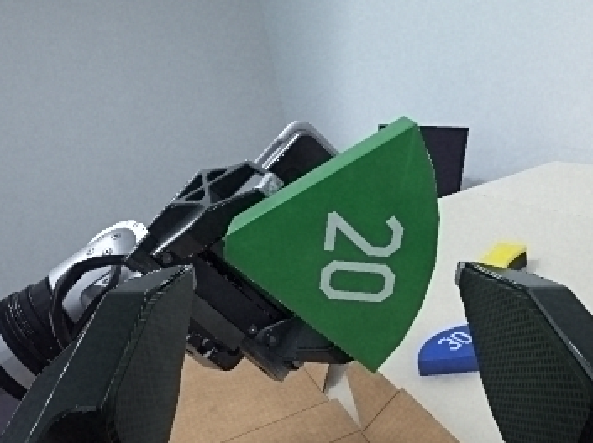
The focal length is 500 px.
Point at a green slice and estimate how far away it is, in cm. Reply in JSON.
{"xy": [328, 262], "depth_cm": 11.5}
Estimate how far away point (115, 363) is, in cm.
6.9
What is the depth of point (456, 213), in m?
0.800
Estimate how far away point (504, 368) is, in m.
0.090
